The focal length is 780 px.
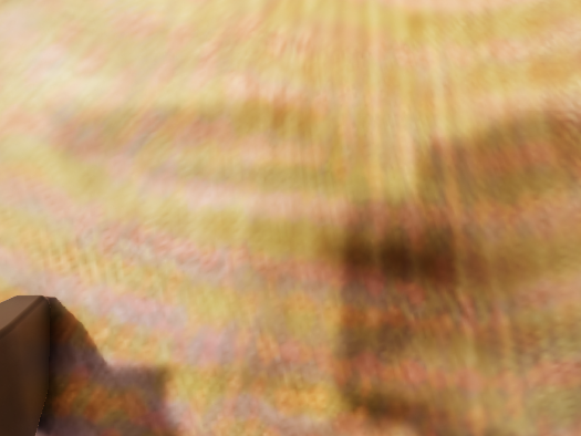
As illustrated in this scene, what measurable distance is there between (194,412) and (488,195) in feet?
0.163

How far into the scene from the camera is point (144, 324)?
106mm

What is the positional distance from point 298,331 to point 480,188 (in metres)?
0.032

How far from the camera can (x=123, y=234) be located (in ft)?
0.352

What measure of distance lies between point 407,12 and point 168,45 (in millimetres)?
34

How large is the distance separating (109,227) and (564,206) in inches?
2.48

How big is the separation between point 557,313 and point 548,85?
3.2cm

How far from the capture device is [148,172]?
108mm

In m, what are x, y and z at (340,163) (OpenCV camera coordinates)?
(0.007, -0.008, 0.108)

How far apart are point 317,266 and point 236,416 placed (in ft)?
0.075

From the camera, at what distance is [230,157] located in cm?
10.8

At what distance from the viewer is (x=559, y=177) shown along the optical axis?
10.8 cm

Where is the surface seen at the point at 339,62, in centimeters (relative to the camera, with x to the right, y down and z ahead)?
(0.7, -2.2, 11.0)

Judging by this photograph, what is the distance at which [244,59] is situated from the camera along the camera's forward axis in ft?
0.361

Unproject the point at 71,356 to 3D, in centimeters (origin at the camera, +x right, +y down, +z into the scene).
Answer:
(-2.9, 1.9, 10.6)

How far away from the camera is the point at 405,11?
0.111 metres

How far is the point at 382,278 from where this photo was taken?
0.106 metres

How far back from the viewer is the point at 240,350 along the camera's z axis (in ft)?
0.345
